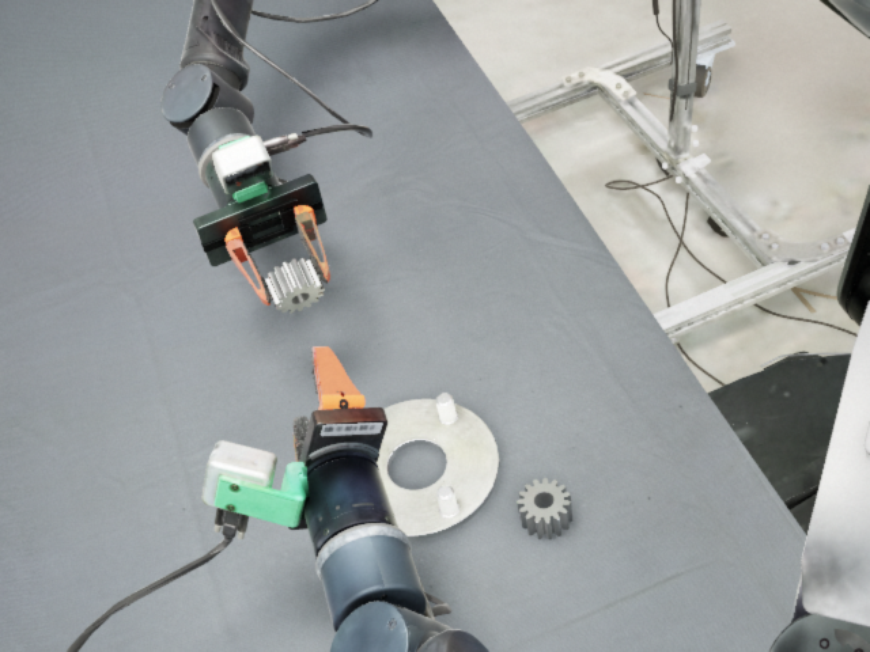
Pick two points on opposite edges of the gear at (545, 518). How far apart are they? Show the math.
Actual size ≈ 4.3 cm
Opposite edges: (541, 483), (548, 539)
Size in pixels = √((548 − 541)² + (539 − 483)²) = 56 px
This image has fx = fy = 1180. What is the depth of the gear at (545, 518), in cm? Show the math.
Distance from the camera = focal length × actual size ÷ size in pixels = 1180 × 4.3 ÷ 56 = 90.6 cm
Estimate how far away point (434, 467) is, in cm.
98.8
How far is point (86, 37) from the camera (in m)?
1.508
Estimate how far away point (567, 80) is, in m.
2.479
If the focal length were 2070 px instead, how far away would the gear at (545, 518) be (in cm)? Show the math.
Distance from the camera = focal length × actual size ÷ size in pixels = 2070 × 4.3 ÷ 56 = 158.9 cm
